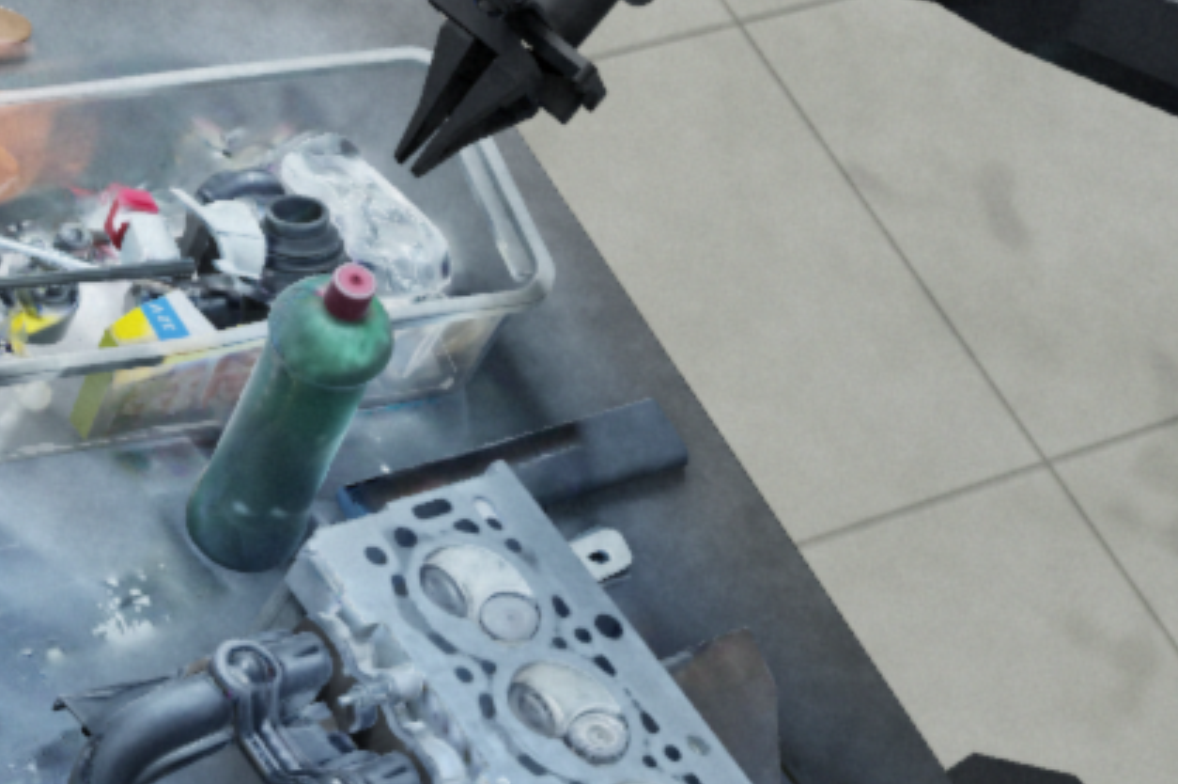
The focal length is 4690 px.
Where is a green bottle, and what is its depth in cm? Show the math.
Position in the image: (317, 396)
Edge pixels: (239, 401), (338, 451)
Size in pixels = sqrt((338 - 239)^2 + (451 - 401)^2) = 111 px
Physical size ≈ 6.2 cm
Depth = focal length * physical size / size in pixels = 4690 * 6.2 / 111 = 262.0 cm
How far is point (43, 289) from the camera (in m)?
2.751
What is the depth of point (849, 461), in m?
4.177
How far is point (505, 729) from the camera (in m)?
2.478
